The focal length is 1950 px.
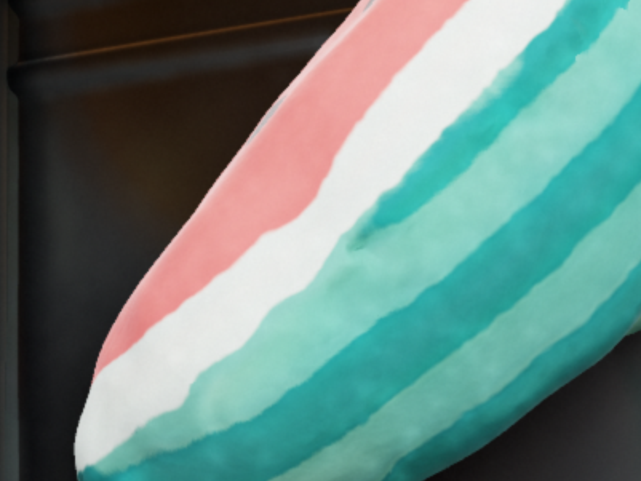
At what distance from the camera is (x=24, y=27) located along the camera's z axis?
297 millimetres

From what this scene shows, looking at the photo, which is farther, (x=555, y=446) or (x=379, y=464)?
(x=555, y=446)

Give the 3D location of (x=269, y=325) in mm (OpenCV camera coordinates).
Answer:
(-5, 9, 209)

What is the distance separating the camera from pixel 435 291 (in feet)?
0.688

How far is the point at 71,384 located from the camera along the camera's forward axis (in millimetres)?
254

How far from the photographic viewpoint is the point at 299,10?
29.2cm

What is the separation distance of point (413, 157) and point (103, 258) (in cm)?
7.0

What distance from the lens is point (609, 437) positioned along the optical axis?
238 mm

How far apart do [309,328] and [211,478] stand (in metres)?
0.021

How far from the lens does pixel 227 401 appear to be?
21.1 cm

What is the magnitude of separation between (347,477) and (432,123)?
0.040m

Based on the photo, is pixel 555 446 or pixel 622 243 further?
pixel 555 446

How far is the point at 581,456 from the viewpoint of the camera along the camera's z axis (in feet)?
0.775

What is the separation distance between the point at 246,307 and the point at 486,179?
29 millimetres

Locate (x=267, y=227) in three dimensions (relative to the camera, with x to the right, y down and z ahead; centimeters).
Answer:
(-0.6, -0.1, 21.4)

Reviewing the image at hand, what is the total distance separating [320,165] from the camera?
21.4cm
